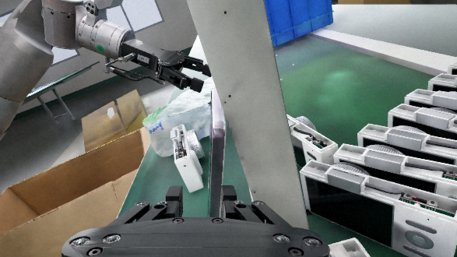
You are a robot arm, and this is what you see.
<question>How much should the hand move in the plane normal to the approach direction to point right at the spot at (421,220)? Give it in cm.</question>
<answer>16.0 cm to the right; 2.4 cm down</answer>
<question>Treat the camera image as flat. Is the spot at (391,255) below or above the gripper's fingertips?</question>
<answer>below</answer>
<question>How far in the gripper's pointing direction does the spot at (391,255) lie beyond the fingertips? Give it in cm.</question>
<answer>4.8 cm</answer>
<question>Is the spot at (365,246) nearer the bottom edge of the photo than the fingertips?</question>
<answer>yes</answer>
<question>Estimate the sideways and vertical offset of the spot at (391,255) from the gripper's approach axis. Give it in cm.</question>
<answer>16.2 cm to the right; 6.9 cm down</answer>
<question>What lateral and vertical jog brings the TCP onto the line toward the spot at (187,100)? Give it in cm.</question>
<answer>4.2 cm to the left; 7.4 cm up</answer>
